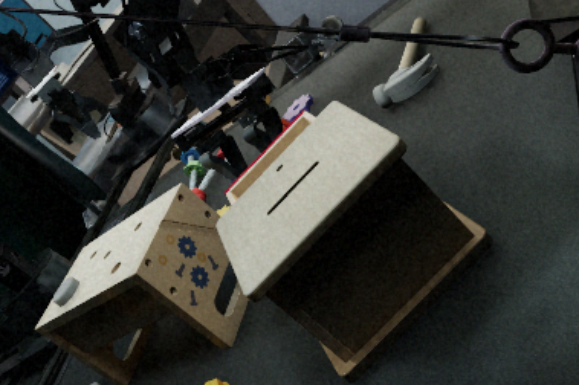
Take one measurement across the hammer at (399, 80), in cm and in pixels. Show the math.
Actual size ~ 6.6 cm
Endpoints: (377, 103), (421, 59)
Size in the image = sqrt((421 - 377)**2 + (103 - 59)**2) = 62 px
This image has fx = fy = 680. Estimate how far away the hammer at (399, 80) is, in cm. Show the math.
Distance from the camera = focal length * actual size / size in the image = 680 * 6.6 / 62 = 72.4 cm
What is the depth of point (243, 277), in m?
0.49
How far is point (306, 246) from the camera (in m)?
0.46
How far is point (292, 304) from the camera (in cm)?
48.3
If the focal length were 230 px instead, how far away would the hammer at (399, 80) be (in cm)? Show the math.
Distance from the camera = focal length * actual size / size in the image = 230 * 6.6 / 62 = 24.5 cm
